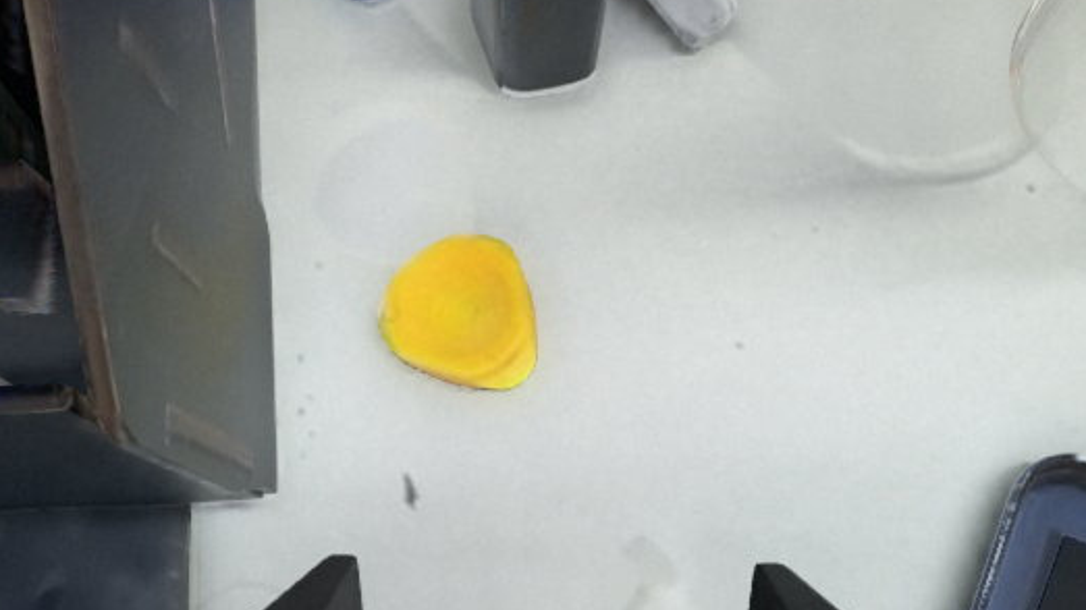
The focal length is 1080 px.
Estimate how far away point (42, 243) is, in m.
0.13
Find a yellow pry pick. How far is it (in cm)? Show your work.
Position in the image: (484, 320)
Opposite edges: (377, 311), (535, 311)
Size in pixels = 535 - 377 = 158 px
True size ≈ 3.0 cm
Depth = focal length * true size / size in pixels = 1080 * 3.0 / 158 = 20.5 cm
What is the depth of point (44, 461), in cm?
15.2
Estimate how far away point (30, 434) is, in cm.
13.5
